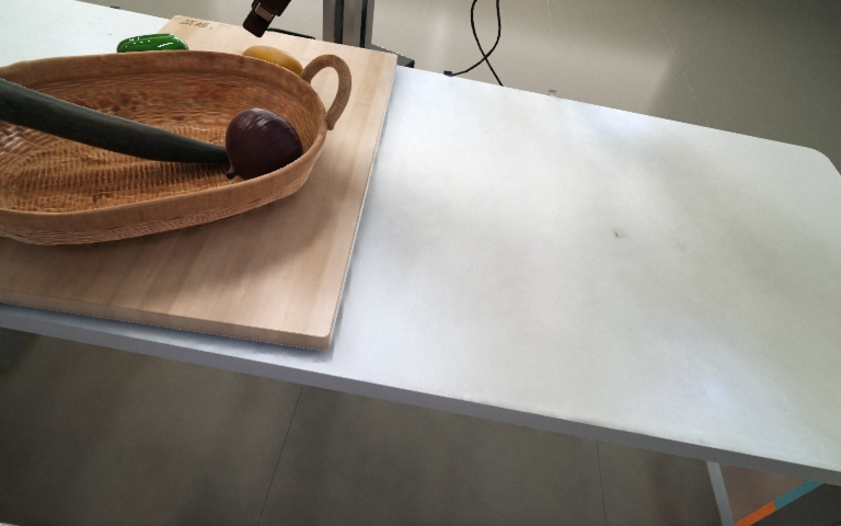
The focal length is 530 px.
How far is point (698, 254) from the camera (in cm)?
66.3
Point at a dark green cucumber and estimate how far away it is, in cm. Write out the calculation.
Position in the image: (114, 135)
Edges: (106, 150), (117, 116)
Apparent size = sqrt((117 - 106)^2 + (150 - 116)^2) = 36 px
True size ≈ 3.5 cm
Depth = focal length * true size / apparent size = 530 * 3.5 / 36 = 51.5 cm
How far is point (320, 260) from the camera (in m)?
0.536
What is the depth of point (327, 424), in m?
1.016
